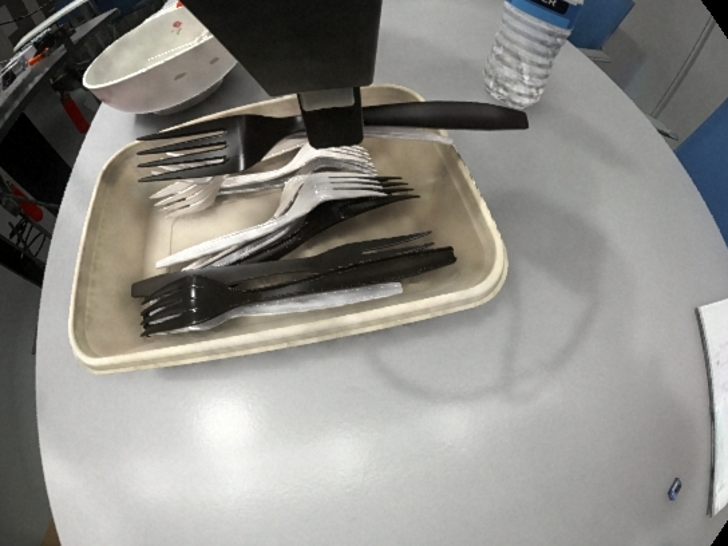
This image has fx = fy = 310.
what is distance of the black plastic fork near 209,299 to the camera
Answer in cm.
Approx. 14.2 centimeters
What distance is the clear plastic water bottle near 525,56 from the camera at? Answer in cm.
Approx. 20.0 centimeters
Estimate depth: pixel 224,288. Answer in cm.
Approx. 14.9 centimeters
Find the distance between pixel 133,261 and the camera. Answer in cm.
Approx. 16.0 centimeters
